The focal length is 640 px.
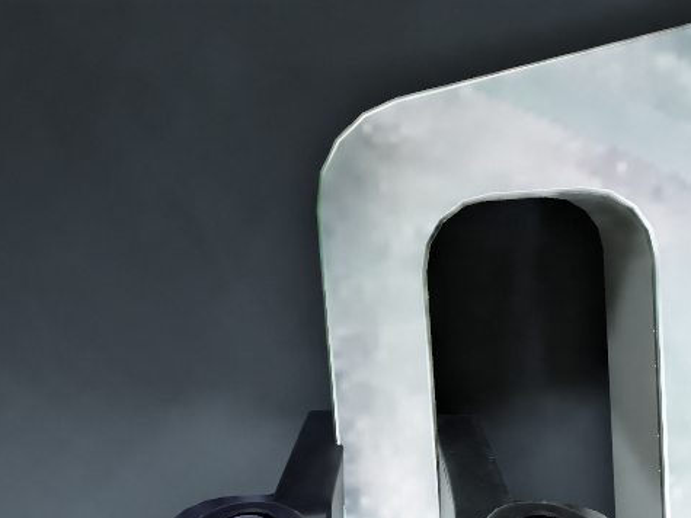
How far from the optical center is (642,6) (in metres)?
0.102

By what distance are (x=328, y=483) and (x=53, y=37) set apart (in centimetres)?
8.6

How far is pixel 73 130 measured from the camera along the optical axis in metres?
0.111

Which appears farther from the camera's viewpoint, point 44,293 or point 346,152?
point 44,293

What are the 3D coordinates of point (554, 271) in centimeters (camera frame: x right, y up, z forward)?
(3.6, -0.2, 10.6)

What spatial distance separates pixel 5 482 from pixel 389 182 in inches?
3.48

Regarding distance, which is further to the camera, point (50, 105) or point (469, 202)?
point (50, 105)

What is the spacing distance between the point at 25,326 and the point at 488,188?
0.083m

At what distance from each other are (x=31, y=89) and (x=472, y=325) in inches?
3.31

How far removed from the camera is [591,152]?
81mm

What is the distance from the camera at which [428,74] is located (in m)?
0.106

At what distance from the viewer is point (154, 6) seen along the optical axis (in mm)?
108

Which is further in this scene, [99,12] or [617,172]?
[99,12]

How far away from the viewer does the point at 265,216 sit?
0.110 m

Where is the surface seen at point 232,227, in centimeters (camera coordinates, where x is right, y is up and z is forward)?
(-1.9, 0.5, 11.0)

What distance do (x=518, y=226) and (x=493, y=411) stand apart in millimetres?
32

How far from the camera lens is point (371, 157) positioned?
0.083m

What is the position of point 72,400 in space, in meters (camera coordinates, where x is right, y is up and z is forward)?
(-0.047, -0.025, 0.115)

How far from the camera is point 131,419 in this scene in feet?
0.375

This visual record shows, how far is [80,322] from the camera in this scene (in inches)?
4.48
